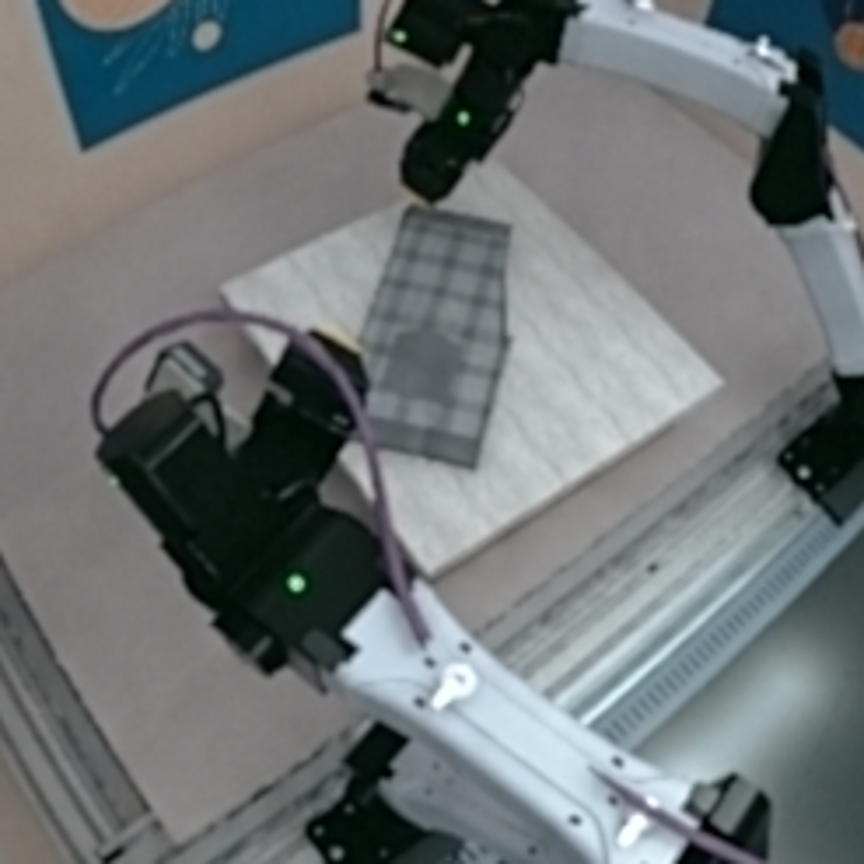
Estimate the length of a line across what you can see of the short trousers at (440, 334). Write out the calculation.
Physical span ≈ 14.2 cm
Endpoints: (367, 314), (506, 353)
Span in pixels = √((506 − 367)² + (353 − 314)²) = 144 px
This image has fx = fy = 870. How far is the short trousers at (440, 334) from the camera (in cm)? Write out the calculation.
Depth = focal length × physical span / span in pixels = 870 × 14.2 / 144 = 85.8 cm
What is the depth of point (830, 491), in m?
0.90
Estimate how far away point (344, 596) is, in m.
0.40
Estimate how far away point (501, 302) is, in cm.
86.2
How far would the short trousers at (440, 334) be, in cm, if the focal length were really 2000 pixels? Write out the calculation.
Depth = focal length × physical span / span in pixels = 2000 × 14.2 / 144 = 197.2 cm
